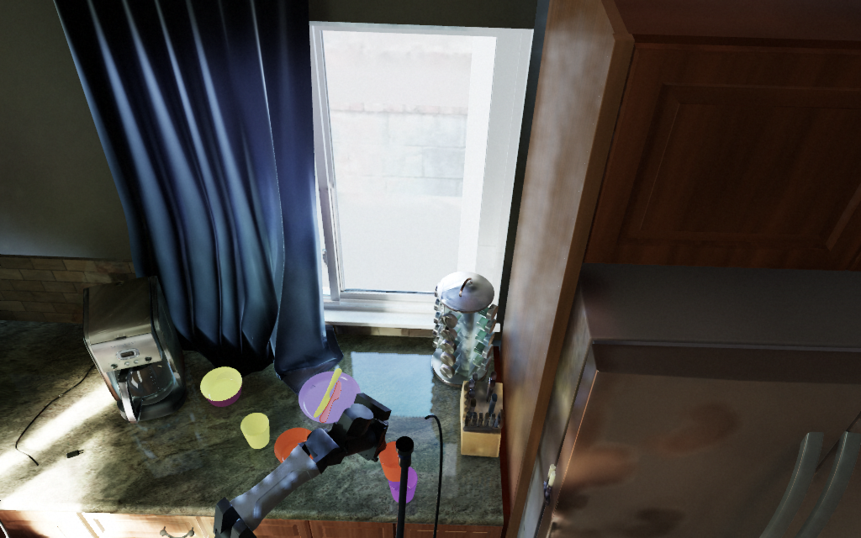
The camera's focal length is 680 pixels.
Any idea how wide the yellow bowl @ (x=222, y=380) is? ~0.12 meters
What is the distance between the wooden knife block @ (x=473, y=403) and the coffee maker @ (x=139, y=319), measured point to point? ~0.91 meters
